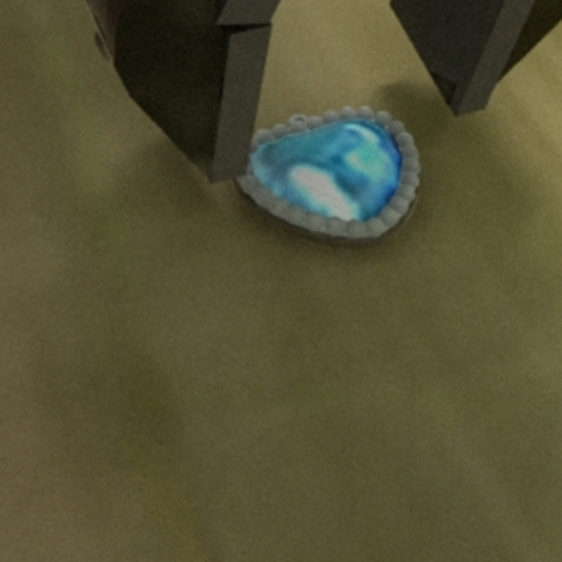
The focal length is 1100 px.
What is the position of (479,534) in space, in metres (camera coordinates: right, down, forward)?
(0.027, 0.034, 0.150)

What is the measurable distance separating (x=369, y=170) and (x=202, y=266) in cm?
3.3

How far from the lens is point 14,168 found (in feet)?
0.625

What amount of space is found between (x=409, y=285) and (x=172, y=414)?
4.4cm

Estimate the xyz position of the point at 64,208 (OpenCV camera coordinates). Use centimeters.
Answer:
(-3.6, -1.2, 18.5)

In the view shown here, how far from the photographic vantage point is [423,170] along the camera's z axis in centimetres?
19.5

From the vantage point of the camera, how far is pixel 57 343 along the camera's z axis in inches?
6.59

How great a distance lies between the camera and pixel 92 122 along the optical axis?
19.9 centimetres

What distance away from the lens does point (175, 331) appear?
17.0 cm

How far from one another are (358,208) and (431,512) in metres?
0.053

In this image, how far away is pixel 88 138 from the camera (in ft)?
0.644

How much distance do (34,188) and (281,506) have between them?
72 mm

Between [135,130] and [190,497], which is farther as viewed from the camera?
[135,130]

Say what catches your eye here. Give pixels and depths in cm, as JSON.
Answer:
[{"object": "blue pendant", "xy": [359, 163], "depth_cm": 18.5}]

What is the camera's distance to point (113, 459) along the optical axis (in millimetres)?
155

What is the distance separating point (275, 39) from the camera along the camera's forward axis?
217mm
